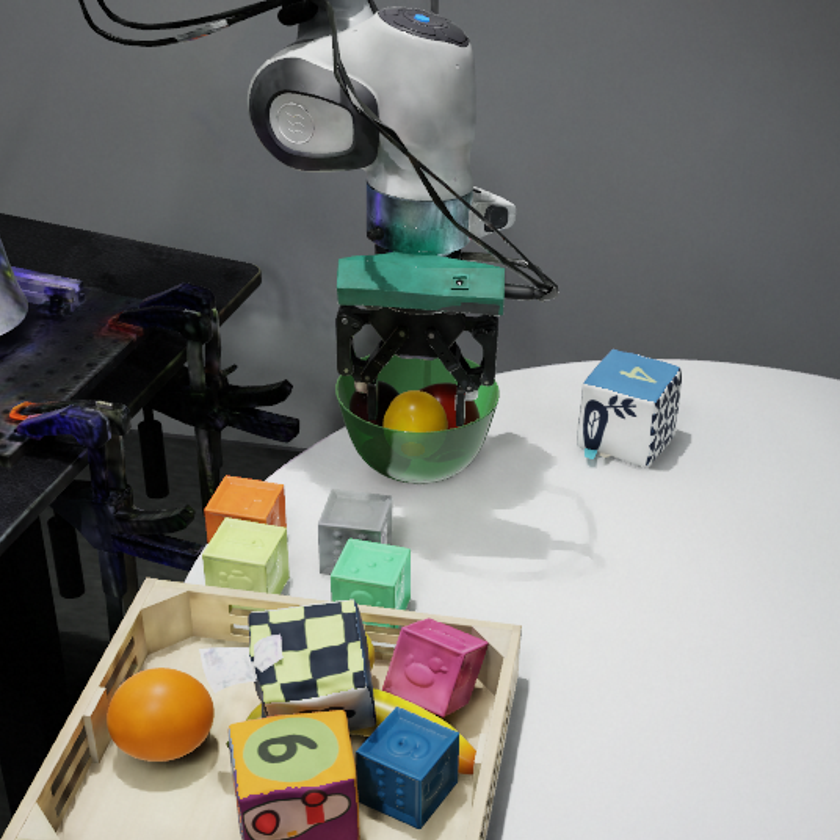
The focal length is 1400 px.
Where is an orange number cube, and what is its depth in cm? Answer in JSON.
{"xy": [287, 781], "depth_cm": 92.0}
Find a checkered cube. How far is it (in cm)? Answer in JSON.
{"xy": [293, 644], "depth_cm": 97.8}
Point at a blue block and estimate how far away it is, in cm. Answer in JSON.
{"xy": [394, 762], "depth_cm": 98.3}
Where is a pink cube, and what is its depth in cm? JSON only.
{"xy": [441, 658], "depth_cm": 105.5}
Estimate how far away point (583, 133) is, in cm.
226.8
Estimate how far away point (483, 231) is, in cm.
120.0
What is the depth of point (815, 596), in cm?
127.5
